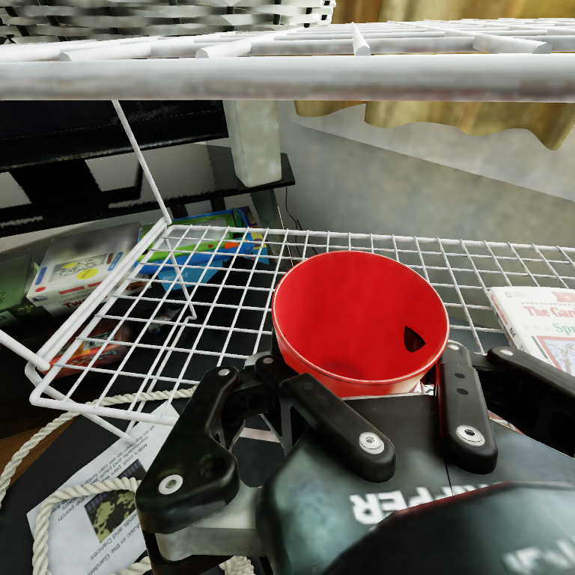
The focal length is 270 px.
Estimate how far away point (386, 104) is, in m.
0.36
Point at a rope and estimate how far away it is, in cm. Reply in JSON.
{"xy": [4, 480], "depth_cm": 32.9}
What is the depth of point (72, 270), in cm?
73.6
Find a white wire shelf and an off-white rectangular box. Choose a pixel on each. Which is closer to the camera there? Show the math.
White wire shelf: at (220, 75), depth ≈ 4.7 cm
Off-white rectangular box: at (253, 168), depth ≈ 65.0 cm
Comparison: 4.7 < 65.0
Answer: white wire shelf
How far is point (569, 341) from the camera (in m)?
0.22
